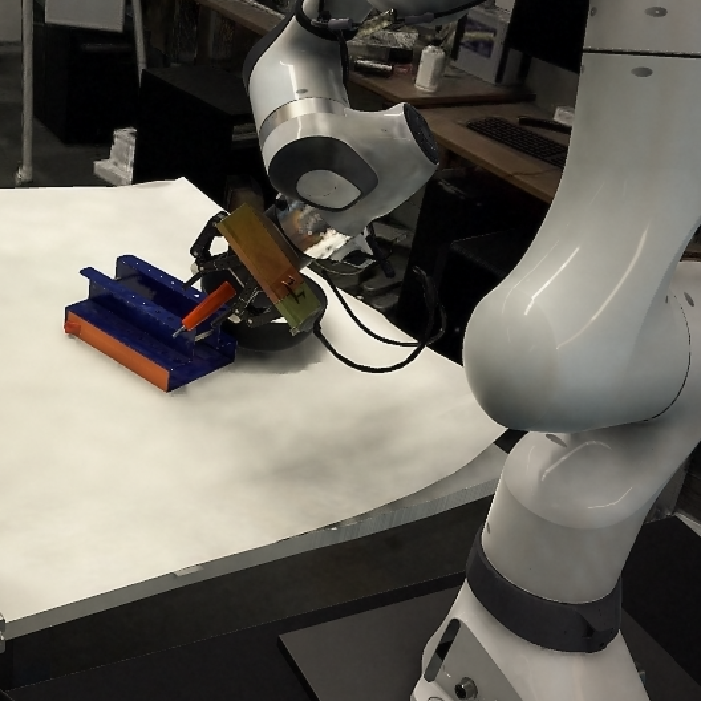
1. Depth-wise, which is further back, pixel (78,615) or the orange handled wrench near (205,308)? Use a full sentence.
Between pixel (78,615) and the orange handled wrench near (205,308), the object deeper in the scene is the orange handled wrench near (205,308).
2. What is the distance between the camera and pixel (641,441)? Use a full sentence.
Looking through the camera, pixel (641,441) is about 747 millimetres away.
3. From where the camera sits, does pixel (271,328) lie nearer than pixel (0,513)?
Nope
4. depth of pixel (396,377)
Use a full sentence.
Along the camera's viewing axis, pixel (396,377) is 1337 millimetres out.
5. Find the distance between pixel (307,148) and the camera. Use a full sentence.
The camera's distance to pixel (307,148) comes out to 965 millimetres.
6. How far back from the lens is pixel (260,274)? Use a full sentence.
The camera's distance to pixel (260,274) comes out to 1062 millimetres.
